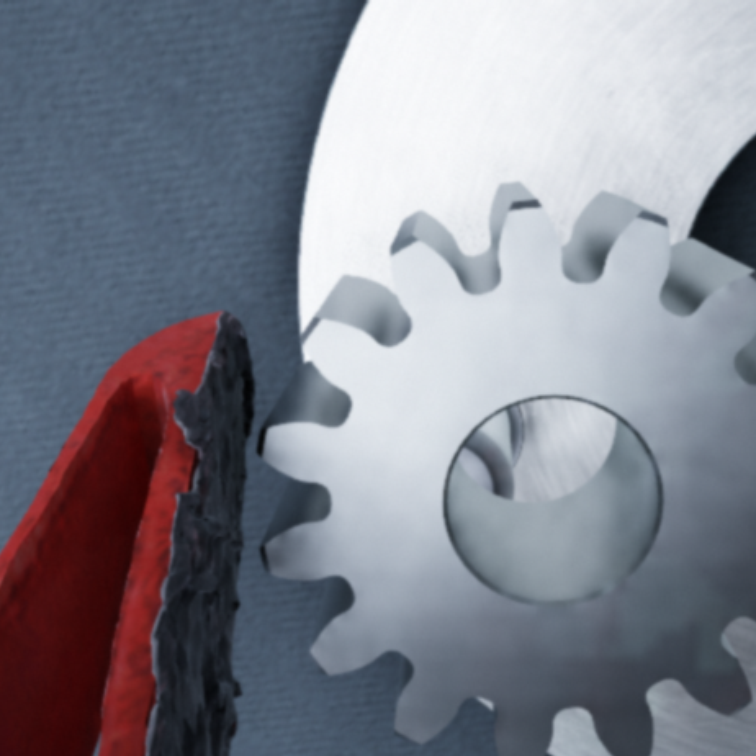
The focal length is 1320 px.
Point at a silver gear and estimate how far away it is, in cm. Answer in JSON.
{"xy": [697, 377], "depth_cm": 9.1}
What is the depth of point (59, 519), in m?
0.08
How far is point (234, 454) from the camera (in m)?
0.10
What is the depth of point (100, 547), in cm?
8.5
